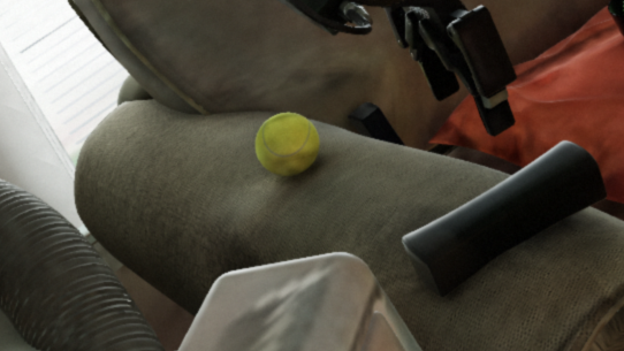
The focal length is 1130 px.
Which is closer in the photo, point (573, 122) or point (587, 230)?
point (587, 230)

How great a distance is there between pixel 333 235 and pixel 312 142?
12.6 centimetres

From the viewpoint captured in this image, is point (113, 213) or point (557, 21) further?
point (557, 21)

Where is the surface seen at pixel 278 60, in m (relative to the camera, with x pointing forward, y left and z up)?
(1.384, 0.042, 0.141)

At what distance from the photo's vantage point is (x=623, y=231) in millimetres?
922

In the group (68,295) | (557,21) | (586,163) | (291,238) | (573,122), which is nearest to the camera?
(586,163)

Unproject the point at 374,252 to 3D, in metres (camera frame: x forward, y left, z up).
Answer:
(0.989, -0.055, -0.067)

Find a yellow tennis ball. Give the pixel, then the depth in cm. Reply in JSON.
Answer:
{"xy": [280, 150], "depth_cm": 111.8}

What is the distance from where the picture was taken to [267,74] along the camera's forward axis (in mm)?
1380

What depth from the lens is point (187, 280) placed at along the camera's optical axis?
122.8 cm

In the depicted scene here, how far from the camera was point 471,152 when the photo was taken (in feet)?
5.170

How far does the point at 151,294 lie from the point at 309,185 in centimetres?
75.4

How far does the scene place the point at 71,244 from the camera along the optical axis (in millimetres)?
1197

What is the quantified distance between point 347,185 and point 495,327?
0.903 feet

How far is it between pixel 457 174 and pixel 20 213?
478 mm

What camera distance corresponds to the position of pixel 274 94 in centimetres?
137.8

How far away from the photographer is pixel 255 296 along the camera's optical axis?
0.749 m

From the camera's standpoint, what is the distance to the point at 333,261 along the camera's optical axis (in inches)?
29.46
